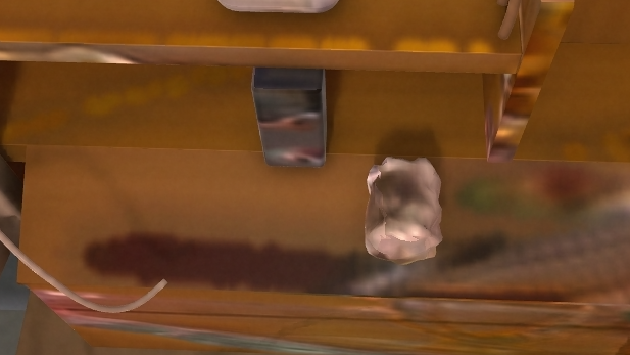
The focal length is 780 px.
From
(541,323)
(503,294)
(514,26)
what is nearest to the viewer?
(514,26)

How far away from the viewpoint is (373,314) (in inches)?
22.18

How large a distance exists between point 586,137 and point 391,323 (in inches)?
7.61

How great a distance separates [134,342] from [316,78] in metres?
0.333

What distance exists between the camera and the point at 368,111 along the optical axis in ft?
1.775

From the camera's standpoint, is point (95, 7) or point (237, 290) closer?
point (95, 7)

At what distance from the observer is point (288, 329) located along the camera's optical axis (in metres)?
0.609

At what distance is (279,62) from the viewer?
0.436m

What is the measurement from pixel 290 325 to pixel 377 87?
7.60 inches

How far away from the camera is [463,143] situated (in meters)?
0.527

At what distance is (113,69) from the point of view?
563 millimetres

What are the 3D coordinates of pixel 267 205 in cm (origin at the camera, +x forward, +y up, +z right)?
(52.5, -1.8, -3.2)

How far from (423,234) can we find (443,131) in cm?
11.1

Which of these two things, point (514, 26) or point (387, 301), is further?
point (387, 301)

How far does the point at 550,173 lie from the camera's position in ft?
1.700

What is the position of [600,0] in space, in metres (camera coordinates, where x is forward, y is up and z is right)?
(0.521, 0.118, 0.191)

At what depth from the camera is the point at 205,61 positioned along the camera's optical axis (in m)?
0.438

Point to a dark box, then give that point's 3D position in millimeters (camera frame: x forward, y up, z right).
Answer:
(299, 141), at (488, 22, -10)
